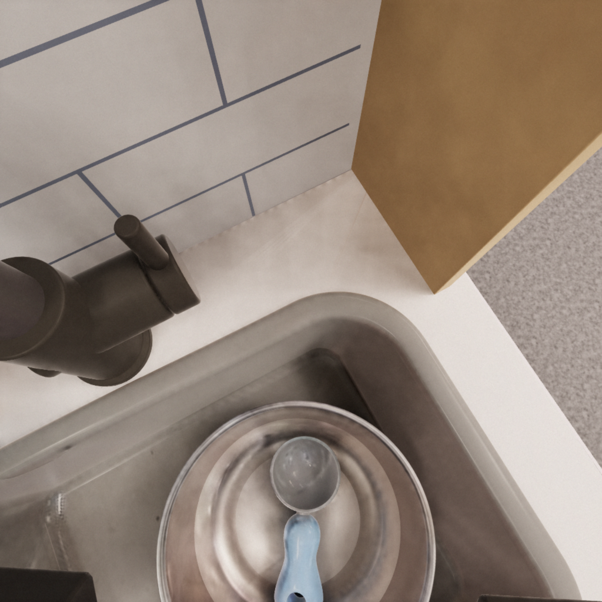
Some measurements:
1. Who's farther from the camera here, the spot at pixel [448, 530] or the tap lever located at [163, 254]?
The spot at pixel [448, 530]
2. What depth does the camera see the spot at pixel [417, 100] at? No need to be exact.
0.13 m
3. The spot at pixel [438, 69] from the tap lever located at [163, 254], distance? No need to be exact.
0.10 m
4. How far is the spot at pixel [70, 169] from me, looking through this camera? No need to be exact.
0.12 m
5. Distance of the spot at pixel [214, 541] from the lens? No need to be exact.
0.22 m
